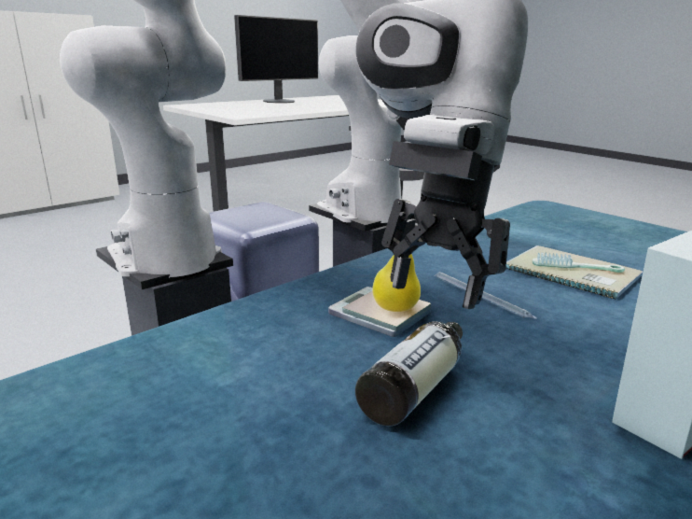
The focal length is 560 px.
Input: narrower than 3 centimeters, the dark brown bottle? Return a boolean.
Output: false
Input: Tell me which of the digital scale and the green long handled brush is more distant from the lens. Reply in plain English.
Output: The green long handled brush is more distant.
